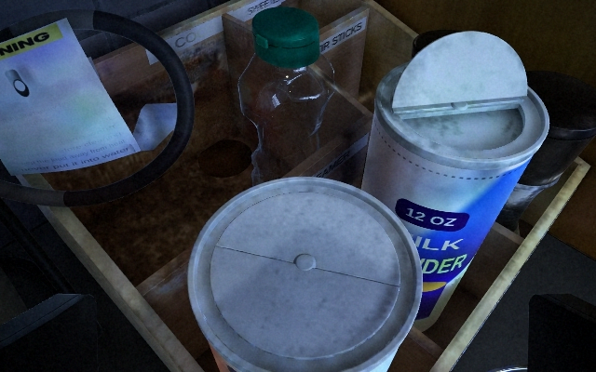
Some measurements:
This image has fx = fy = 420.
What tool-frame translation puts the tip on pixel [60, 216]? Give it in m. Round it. 0.13 m left, 0.01 m up, 0.12 m forward
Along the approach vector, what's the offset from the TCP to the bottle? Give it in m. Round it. roughly 0.17 m
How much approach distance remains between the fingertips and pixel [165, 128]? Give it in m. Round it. roughly 0.13 m
